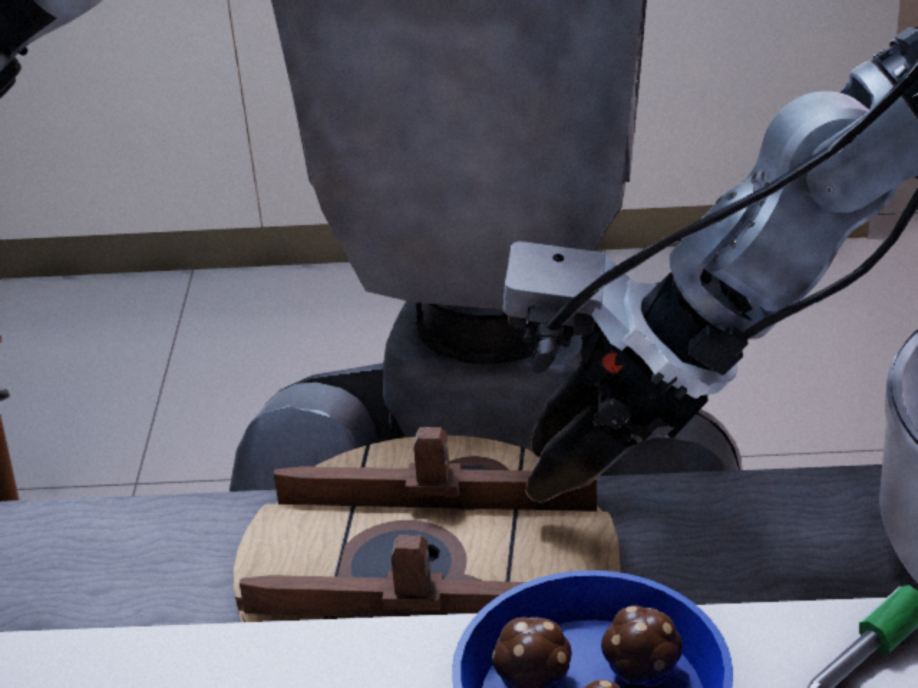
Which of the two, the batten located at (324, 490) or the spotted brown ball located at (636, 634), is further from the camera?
batten
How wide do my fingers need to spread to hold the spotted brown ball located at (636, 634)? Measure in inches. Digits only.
1.1
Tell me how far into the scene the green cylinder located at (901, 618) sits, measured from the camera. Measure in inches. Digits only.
24.4
